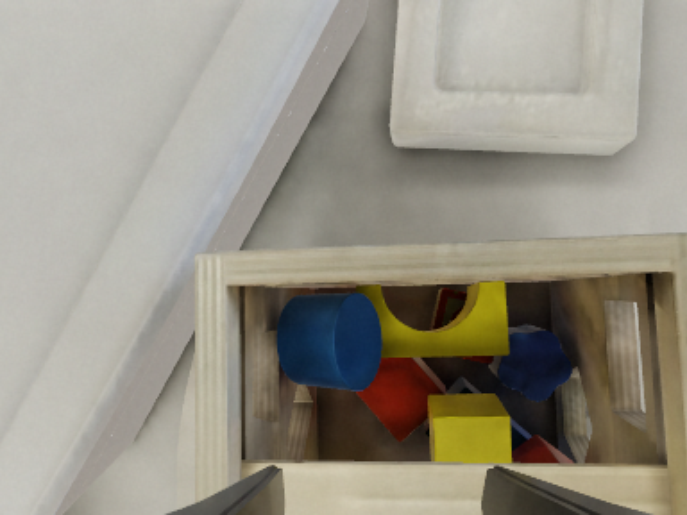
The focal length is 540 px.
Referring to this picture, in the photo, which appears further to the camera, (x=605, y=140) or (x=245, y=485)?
(x=605, y=140)

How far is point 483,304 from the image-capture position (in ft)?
0.706

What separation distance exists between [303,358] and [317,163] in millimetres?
133

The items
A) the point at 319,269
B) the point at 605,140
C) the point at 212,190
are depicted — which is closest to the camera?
the point at 319,269

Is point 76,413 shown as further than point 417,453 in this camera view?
No

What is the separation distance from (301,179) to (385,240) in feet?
0.189

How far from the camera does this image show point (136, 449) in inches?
11.92

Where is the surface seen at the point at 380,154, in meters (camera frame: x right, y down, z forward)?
(0.020, -0.056, 0.293)

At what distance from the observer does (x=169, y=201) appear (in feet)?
0.581

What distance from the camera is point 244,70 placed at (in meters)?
0.176

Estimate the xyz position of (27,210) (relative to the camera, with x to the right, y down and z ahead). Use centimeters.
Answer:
(-11.1, -1.7, 19.0)

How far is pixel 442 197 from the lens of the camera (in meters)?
0.287

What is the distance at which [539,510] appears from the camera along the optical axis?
0.255 ft

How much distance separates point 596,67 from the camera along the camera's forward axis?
0.834 feet

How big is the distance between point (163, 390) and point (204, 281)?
0.568 ft

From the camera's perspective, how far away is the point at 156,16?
0.188 metres

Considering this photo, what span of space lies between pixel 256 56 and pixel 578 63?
17.6cm
